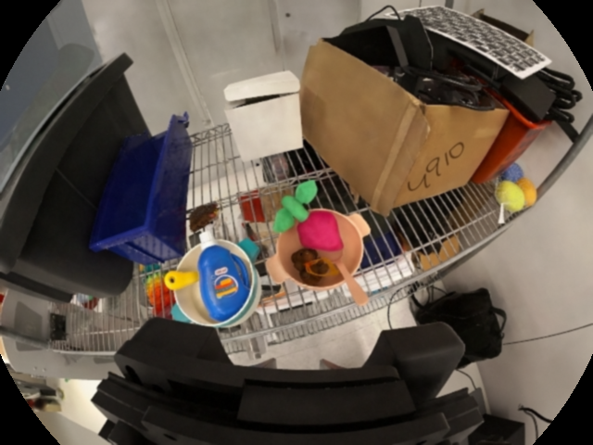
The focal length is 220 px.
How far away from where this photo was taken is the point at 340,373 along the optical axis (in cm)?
3.3

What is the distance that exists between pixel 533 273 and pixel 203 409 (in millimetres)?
885

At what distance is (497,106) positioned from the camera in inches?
9.45

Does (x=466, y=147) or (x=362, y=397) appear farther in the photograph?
(x=466, y=147)

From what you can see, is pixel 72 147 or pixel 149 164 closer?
pixel 72 147

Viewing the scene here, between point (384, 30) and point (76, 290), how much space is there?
63.9 cm

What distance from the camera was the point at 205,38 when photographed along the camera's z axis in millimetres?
699

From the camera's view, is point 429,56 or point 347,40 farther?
point 347,40

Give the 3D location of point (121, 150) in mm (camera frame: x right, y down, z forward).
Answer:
(-365, -150, 350)

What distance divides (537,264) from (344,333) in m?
0.84

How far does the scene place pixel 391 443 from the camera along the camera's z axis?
18mm

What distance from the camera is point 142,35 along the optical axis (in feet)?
1.82

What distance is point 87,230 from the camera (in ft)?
0.80

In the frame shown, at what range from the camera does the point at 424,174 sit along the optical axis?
309 millimetres

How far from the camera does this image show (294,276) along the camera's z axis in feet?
1.04

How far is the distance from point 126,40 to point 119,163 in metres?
0.81

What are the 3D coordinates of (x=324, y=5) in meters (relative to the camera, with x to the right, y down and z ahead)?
(0.134, -1.033, 0.698)
